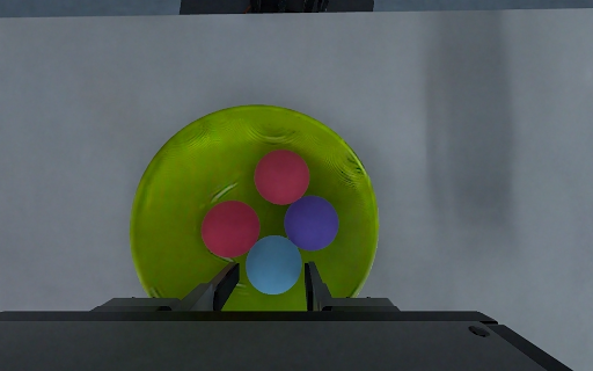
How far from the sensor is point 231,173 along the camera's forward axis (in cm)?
17.3

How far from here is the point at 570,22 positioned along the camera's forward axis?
8.96 inches

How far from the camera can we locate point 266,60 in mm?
185

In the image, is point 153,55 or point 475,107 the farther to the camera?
point 475,107

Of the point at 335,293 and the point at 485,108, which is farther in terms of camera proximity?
the point at 485,108

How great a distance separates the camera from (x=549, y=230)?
0.224 metres

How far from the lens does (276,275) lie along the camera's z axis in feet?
0.460

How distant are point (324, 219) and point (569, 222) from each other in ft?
0.891

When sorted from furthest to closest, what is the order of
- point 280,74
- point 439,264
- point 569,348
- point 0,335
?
point 569,348, point 439,264, point 280,74, point 0,335

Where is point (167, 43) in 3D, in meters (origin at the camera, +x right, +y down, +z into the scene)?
(-0.101, -0.111, 0.175)

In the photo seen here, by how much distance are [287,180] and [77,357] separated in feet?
0.361

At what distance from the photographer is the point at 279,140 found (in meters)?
0.164

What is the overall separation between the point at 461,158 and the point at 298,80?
168 millimetres

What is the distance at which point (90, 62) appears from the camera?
167 mm

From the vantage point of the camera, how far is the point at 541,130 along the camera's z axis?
0.730ft

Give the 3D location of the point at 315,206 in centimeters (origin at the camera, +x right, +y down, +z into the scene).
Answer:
(1.3, 1.4, 14.9)

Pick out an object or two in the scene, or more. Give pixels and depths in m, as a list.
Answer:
- light blue ping pong ball [279,268]: 0.141 m
- red ping pong ball [280,172]: 0.141 m
- purple ping pong ball [314,215]: 0.146 m

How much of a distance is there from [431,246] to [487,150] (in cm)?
10.7
